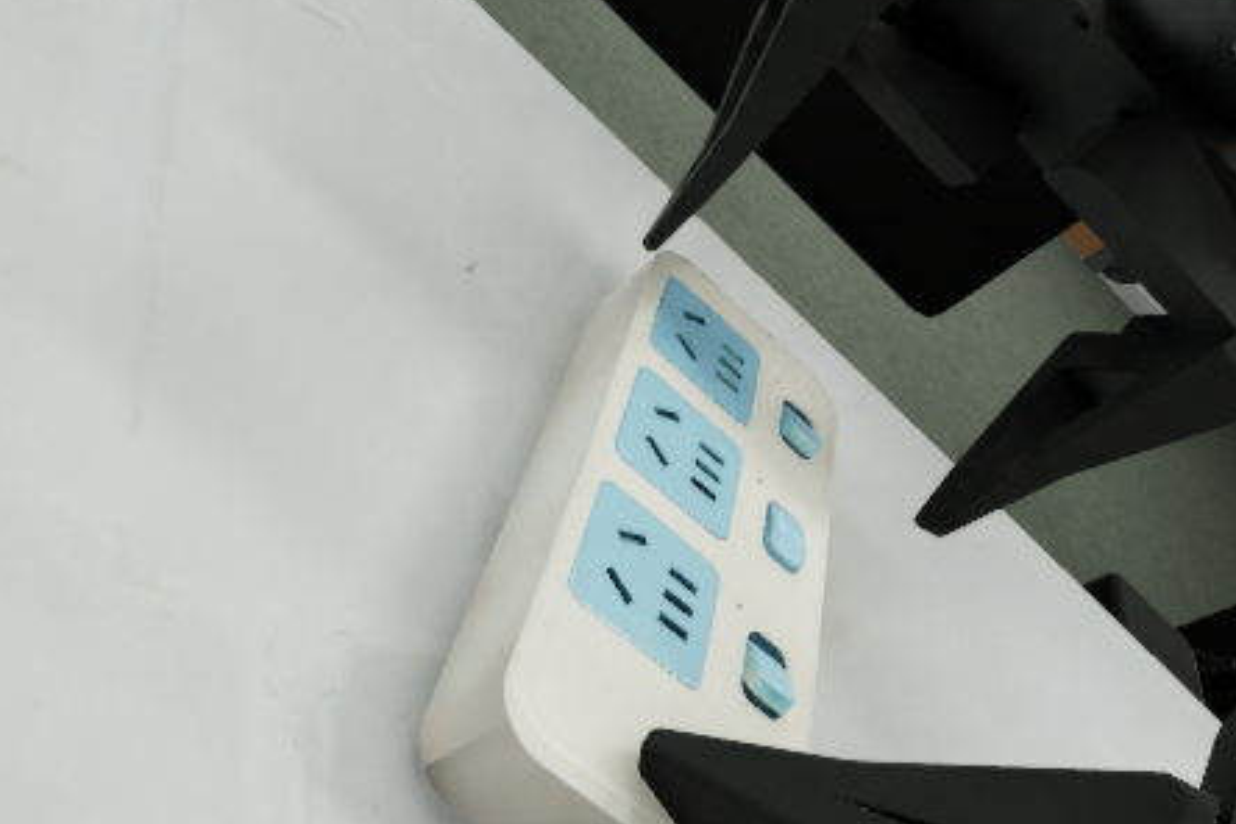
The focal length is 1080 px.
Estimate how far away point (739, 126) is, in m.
0.25
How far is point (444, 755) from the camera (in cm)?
18.6
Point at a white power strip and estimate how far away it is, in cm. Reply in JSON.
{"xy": [619, 585], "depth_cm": 20.7}
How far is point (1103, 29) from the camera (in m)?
0.23
